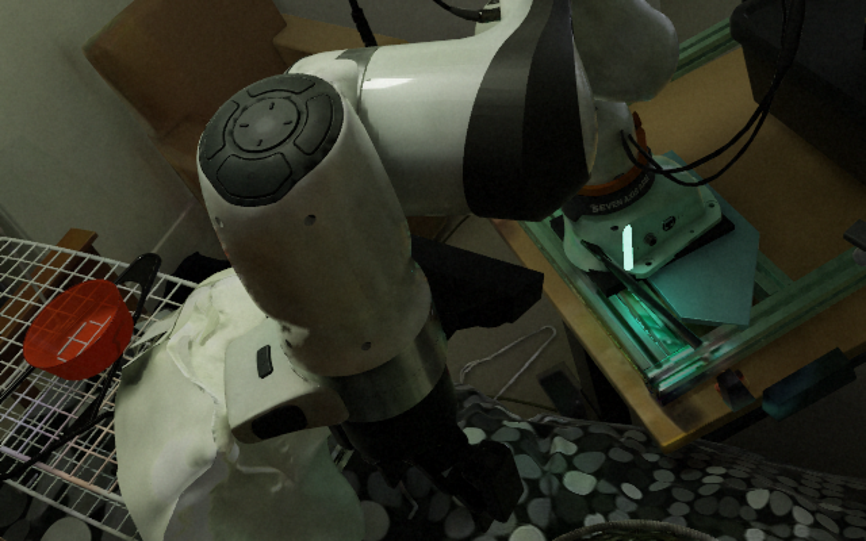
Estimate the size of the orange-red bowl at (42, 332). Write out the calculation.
Real size ≈ 12.0 cm
Opposite edges: (25, 359), (128, 308)
Apparent size = √((128 - 25)² + (359 - 308)²) = 115 px
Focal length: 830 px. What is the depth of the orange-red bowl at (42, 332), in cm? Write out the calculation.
Distance from the camera = focal length · real size / apparent size = 830 · 12.0 / 115 = 86.6 cm
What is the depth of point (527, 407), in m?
2.053
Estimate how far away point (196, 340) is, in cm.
79.6
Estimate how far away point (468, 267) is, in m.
0.521
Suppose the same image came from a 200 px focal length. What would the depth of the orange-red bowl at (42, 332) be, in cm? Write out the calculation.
Distance from the camera = focal length · real size / apparent size = 200 · 12.0 / 115 = 20.9 cm
